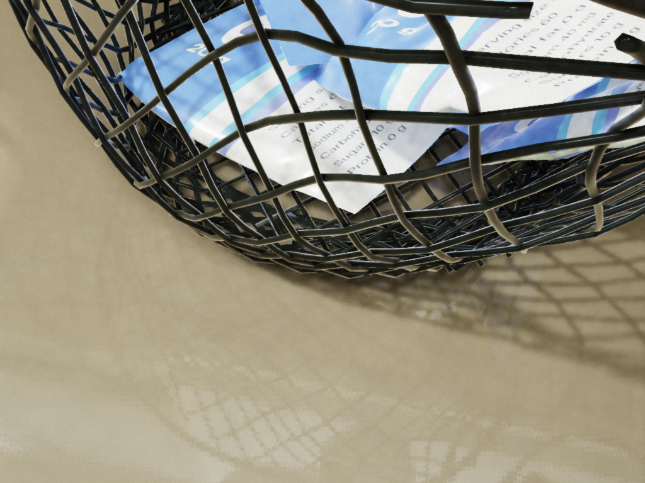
What's the camera's distance to the black wire basket at (523, 231) (cm)? Number only. Answer: 13.6
which is nearer, the surface at (270, 478) or the surface at (592, 194) Answer: surface at (592, 194)
What's the depth to the surface at (174, 263) (cm)? Number only. Answer: 13.7
How far does the camera sit from the surface at (622, 83) (cm)? Number only. Answer: 12.5
How much distance separates the camera from the surface at (329, 290) (cm)? Number only. Answer: 13.7
